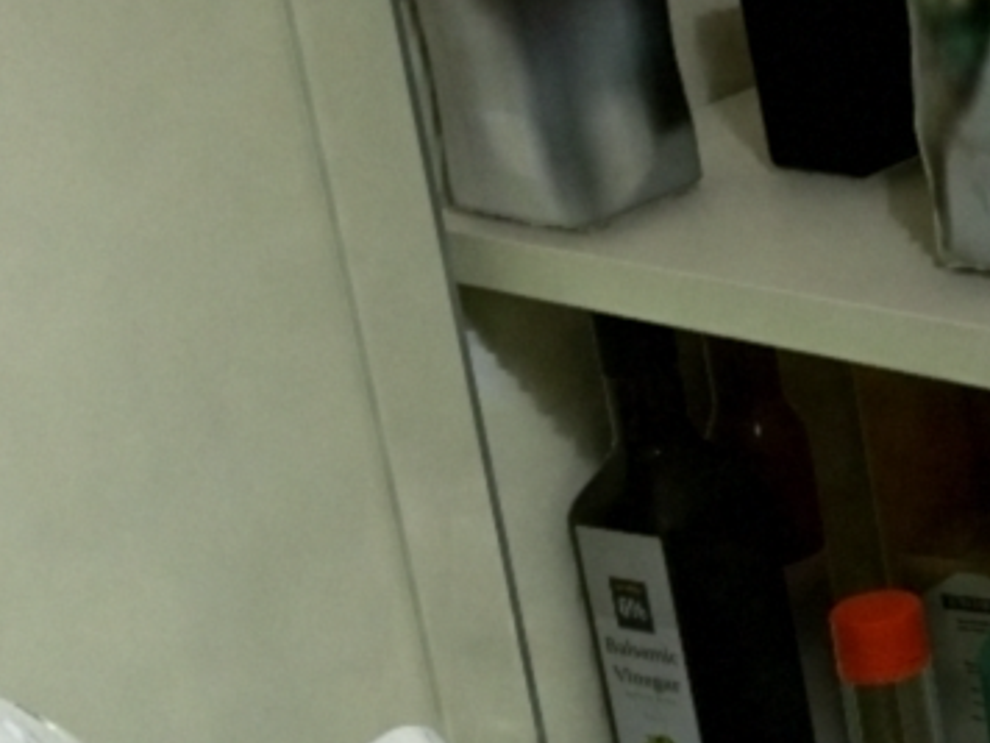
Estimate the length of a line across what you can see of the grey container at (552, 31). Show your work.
Real size ≈ 9.1 cm
Opposite edges: (428, 57), (670, 7)
Size in the image = sqrt((670 - 428)^2 + (57 - 7)^2) = 247 px
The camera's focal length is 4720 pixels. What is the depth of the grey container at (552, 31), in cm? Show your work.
Depth = focal length * real size / size in the image = 4720 * 9.1 / 247 = 173.9 cm
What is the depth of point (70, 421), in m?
1.583
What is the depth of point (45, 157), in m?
1.560
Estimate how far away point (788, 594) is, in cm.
181.2
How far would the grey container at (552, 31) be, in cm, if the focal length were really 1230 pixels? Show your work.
Depth = focal length * real size / size in the image = 1230 * 9.1 / 247 = 45.3 cm
